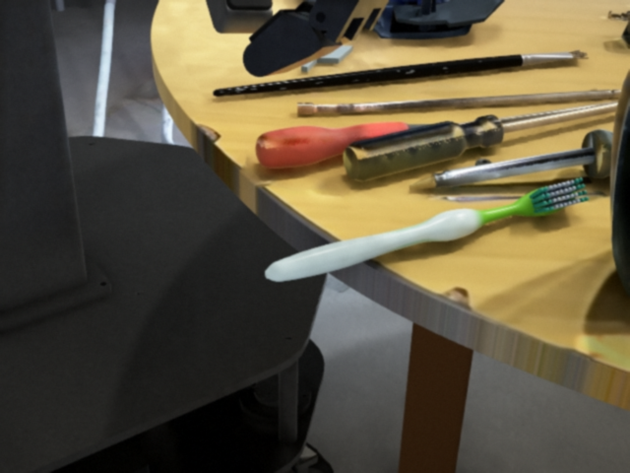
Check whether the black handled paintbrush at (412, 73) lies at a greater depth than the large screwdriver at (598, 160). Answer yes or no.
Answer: Yes.
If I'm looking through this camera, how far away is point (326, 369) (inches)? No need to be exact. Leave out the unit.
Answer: 62
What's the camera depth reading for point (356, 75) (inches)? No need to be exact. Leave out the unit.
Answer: 23
